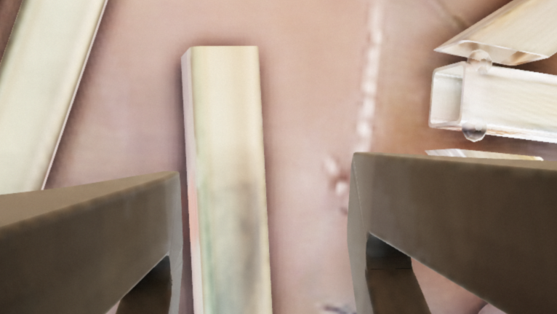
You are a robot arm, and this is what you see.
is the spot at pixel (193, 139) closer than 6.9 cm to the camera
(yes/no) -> No.
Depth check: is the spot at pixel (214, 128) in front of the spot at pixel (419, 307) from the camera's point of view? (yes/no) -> No.
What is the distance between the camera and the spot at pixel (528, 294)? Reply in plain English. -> The camera is 4.1 cm from the spot at pixel (528, 294).
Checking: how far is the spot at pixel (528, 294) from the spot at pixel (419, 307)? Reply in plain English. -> 4.0 cm or so.
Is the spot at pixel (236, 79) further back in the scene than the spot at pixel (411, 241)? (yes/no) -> Yes.
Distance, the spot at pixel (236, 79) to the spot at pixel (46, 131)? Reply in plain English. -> Around 3.2 cm.
